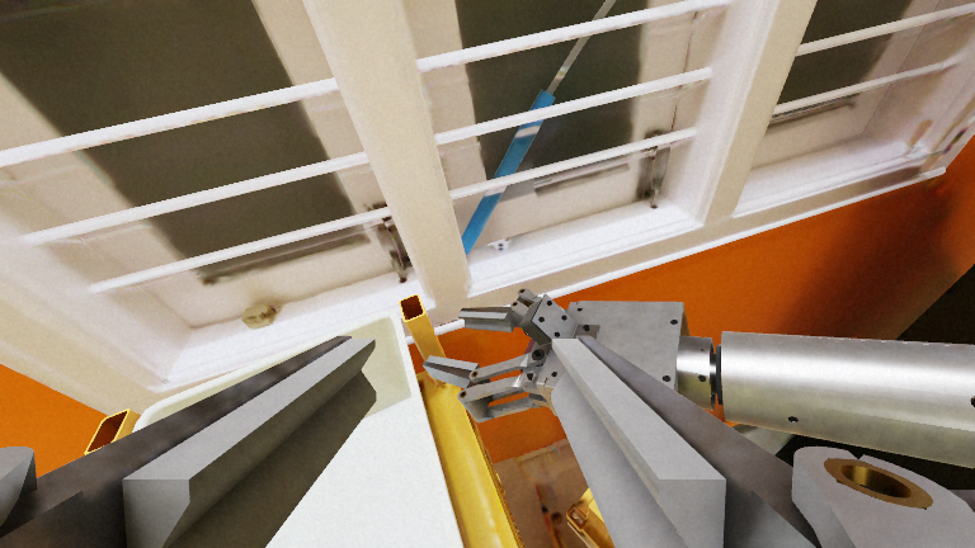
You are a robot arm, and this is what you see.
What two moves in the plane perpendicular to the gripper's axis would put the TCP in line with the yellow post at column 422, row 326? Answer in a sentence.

The alignment correction needed for the yellow post at column 422, row 326 in the gripper frame is 2.3 inches to the left and 1.4 inches down.

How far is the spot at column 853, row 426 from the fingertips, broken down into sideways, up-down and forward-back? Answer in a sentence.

To bring the fingertips to the spot at column 853, row 426, the gripper must move 6.6 inches to the right, 1.6 inches down and 1.4 inches forward.

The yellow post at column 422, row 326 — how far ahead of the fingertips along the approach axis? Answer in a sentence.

Depth-wise, along the approach, the yellow post at column 422, row 326 lies in front of the fingers by 8.4 inches.

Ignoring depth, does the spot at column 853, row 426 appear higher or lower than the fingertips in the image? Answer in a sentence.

In the image, the spot at column 853, row 426 appears lower than the fingertips.

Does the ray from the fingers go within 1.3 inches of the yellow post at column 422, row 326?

no

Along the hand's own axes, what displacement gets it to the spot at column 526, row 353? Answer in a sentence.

The fingertips will meet the spot at column 526, row 353 after a gripper-frame move of 1.5 inches to the right, 1.7 inches down and 6.0 inches forward.

